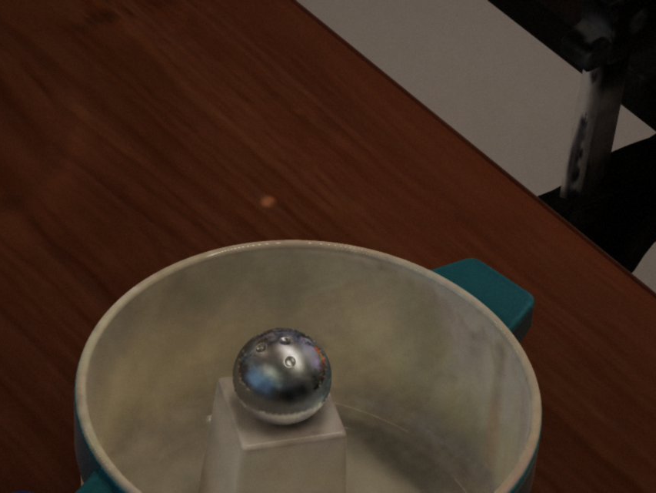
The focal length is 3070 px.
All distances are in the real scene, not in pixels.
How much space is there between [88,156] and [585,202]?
183mm

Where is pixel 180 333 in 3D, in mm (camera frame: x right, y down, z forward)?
(-42, 25, 865)

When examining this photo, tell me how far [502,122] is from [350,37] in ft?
0.484

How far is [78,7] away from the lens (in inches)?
41.23

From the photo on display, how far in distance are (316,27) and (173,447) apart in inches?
8.62

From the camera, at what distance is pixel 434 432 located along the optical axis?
2.893ft

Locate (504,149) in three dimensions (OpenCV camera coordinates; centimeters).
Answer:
(12.7, -7.0, 221.6)

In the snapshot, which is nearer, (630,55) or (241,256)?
(241,256)

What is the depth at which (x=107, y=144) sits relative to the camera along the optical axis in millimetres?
990

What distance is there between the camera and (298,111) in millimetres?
1010

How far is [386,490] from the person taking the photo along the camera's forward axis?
87.1cm

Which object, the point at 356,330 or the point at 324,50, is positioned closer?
the point at 356,330

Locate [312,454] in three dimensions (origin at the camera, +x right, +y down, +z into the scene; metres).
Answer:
(-0.004, 0.055, 0.805)

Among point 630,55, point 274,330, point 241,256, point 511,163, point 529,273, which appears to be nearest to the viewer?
point 274,330

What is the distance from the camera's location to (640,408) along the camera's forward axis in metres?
0.910

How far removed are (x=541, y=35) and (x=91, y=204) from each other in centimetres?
20.0

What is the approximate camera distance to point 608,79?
103.6 cm

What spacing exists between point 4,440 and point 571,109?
1.411 metres

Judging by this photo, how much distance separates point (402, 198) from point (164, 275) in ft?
0.492

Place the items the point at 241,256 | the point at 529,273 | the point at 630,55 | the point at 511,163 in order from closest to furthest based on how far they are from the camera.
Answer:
the point at 241,256 → the point at 529,273 → the point at 630,55 → the point at 511,163

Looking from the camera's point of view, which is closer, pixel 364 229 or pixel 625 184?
pixel 364 229

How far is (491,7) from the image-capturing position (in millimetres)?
2350

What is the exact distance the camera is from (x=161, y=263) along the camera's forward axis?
946 mm
